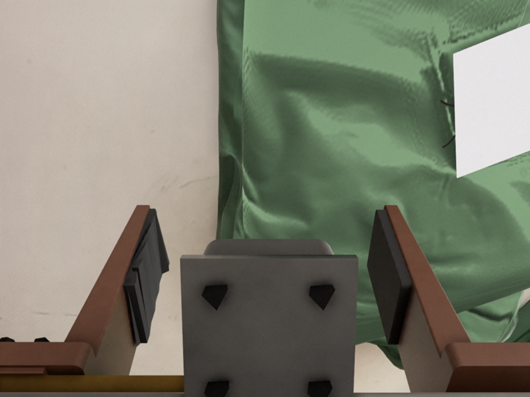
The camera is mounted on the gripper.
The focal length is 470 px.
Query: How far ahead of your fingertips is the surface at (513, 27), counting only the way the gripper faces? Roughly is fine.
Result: Approximately 3 centimeters.
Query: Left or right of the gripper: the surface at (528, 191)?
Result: It's right for the surface at (528, 191).
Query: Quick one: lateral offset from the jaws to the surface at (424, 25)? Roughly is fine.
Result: Something like 5 centimeters right.
